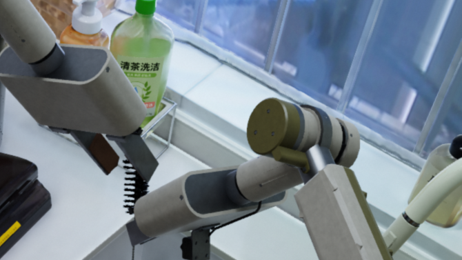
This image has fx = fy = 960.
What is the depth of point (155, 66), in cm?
154.1
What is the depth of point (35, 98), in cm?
99.2
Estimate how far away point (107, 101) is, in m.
0.94
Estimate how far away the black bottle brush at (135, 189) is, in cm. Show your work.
Real span ≈ 2.7 cm
Edges: (123, 189), (147, 190)
Span in pixels = √((147 - 123)² + (190 - 189)²) = 24 px
Depth = focal length · real span / span in pixels = 960 · 2.7 / 24 = 108.0 cm
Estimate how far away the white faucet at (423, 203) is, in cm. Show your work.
Real span ≈ 2.8 cm
Edges: (416, 196), (433, 212)
Span in pixels = √((433 - 416)² + (212 - 196)²) = 23 px
Depth = focal length · real span / span in pixels = 960 · 2.8 / 23 = 116.9 cm
